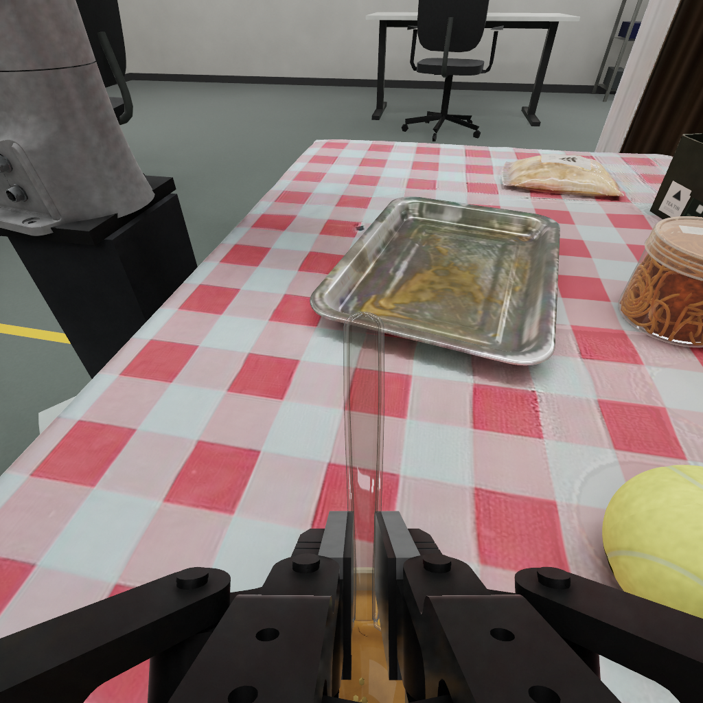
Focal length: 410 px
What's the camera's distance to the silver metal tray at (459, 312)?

13.4 inches.

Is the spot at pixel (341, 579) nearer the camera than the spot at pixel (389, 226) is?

Yes.

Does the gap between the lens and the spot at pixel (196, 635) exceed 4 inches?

No.

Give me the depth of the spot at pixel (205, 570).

2.7 inches.

